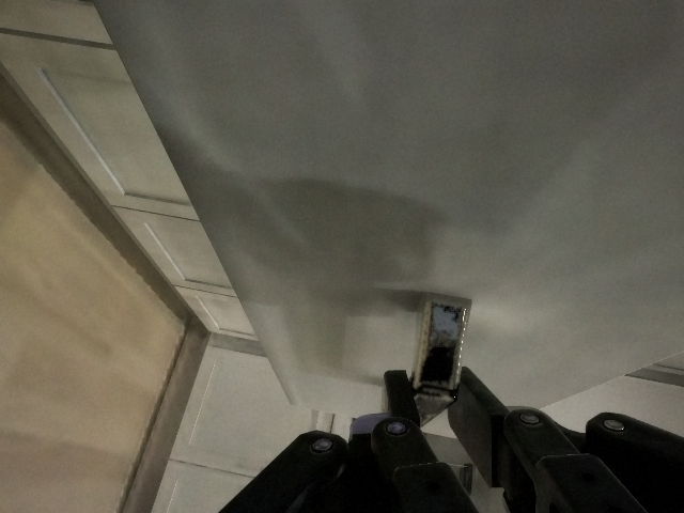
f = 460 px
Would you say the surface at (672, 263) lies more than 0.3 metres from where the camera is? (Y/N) N
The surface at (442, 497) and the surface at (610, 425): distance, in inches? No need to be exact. 2 inches
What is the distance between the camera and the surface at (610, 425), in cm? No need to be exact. 11 centimetres
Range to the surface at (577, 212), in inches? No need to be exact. 4 inches
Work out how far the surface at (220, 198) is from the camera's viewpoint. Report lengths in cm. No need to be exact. 12 centimetres
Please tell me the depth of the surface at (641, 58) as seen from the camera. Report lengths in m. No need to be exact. 0.07 metres
